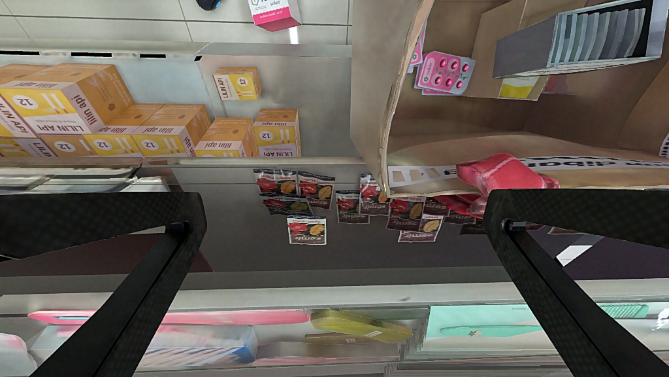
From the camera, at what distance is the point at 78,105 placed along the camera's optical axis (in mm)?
456

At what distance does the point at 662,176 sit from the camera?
0.27 meters

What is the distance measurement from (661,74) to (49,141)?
43.01 inches

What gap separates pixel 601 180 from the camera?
0.26 metres

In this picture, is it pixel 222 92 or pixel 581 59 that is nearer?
pixel 581 59

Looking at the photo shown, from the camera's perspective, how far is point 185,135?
52.1 centimetres

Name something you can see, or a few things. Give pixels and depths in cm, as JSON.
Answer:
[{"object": "sachet", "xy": [279, 207], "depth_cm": 44.1}, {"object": "pink capsule blister pack", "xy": [453, 74], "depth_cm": 53.3}, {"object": "orange carton", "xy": [59, 91], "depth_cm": 42.8}, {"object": "small yellow box", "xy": [242, 87], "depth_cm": 52.7}]

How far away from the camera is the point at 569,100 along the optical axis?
19.49 inches

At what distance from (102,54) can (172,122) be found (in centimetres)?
20.8

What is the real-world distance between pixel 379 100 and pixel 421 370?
39.7 centimetres

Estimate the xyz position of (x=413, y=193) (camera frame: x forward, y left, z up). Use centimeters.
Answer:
(24.8, -8.3, -0.5)

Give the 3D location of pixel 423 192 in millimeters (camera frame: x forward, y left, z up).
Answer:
(250, -95, -5)

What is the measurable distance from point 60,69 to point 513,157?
0.82m

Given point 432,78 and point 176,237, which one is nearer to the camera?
point 176,237

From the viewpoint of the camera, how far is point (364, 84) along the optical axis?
367 mm

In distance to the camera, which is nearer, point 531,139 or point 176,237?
point 176,237

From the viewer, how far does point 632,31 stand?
1.103ft

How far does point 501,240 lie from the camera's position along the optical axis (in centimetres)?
7.2
